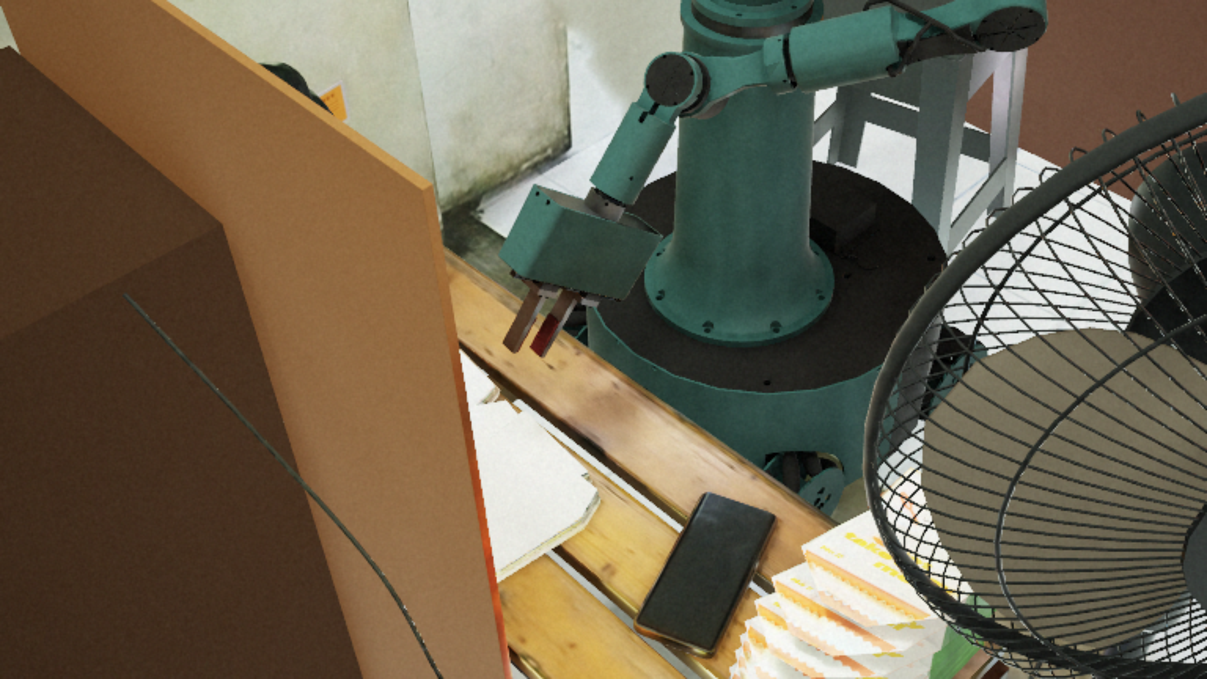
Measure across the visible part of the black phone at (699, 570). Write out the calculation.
Actual size ~ 7.9 cm
Opposite edges: (668, 555), (745, 592)
Size in pixels = sqrt((745 - 668)**2 + (592 - 555)**2) = 85 px
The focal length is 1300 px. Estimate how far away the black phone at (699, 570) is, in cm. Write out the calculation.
Depth = focal length * actual size / size in pixels = 1300 * 7.9 / 85 = 120.8 cm
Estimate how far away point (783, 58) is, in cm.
114.0
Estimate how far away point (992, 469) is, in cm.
64.0
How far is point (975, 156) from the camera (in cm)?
217.6
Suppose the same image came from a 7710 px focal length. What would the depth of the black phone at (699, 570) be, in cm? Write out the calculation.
Depth = focal length * actual size / size in pixels = 7710 * 7.9 / 85 = 716.6 cm
